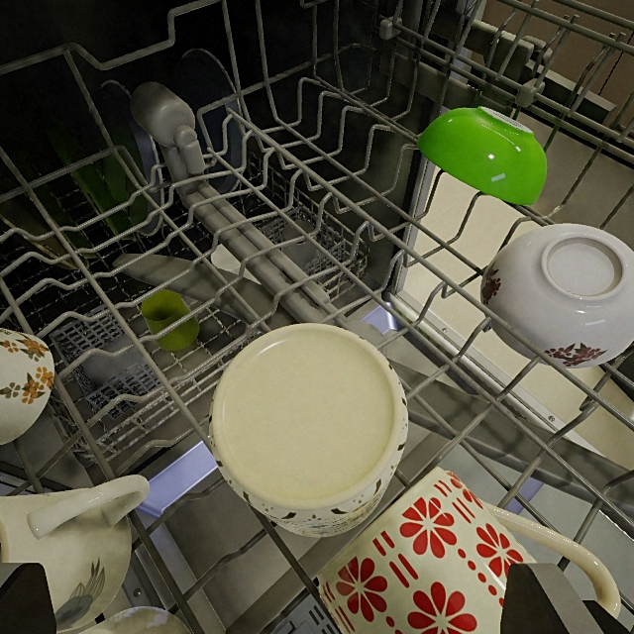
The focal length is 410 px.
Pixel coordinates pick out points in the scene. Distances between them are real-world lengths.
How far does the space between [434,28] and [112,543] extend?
47.2 cm

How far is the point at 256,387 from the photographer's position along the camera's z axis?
167 mm

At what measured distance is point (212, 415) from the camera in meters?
0.159

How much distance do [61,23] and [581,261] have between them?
0.739 meters

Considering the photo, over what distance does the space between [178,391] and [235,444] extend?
522 millimetres

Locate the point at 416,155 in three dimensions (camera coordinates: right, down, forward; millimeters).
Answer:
(123, -200, 509)

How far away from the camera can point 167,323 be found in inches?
23.30

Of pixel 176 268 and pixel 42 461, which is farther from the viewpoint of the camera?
pixel 42 461

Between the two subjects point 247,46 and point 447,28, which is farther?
point 247,46

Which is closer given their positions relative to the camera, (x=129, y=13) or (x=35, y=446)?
(x=35, y=446)

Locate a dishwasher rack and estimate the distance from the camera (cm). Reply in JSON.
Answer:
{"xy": [145, 430], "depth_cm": 56.1}

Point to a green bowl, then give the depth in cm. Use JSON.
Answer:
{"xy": [476, 148], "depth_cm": 29.5}

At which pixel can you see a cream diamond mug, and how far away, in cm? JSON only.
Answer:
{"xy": [301, 452], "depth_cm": 15.3}

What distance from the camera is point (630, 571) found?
0.500m

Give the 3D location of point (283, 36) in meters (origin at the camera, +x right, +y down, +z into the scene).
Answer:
(-0.046, -0.391, 0.576)

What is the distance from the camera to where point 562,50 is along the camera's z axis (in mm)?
1107

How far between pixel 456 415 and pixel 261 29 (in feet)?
1.150

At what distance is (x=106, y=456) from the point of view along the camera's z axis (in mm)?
587

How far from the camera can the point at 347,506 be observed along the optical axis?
14.4 centimetres

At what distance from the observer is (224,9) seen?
322 millimetres
